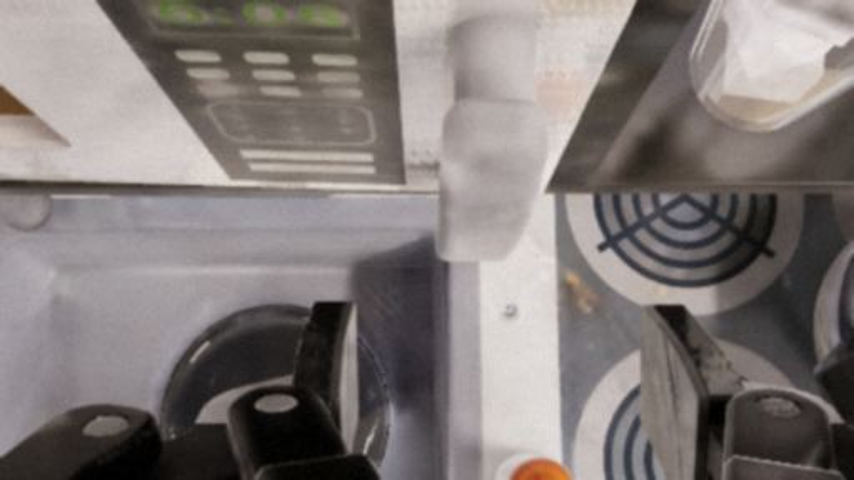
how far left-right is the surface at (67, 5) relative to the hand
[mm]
71 millimetres to the left
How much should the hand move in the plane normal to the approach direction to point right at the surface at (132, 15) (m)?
0.061 metres to the left, then 0.056 metres up
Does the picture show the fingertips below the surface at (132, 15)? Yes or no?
yes
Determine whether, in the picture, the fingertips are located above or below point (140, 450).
above
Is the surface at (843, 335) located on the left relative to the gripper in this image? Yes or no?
no
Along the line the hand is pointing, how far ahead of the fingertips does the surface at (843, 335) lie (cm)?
around 24.6 centimetres
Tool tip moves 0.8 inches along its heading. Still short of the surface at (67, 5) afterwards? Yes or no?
no
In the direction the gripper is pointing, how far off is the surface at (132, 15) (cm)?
around 1.3 centimetres
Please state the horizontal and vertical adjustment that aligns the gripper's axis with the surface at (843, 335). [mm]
167 millimetres to the right, then 94 millimetres down
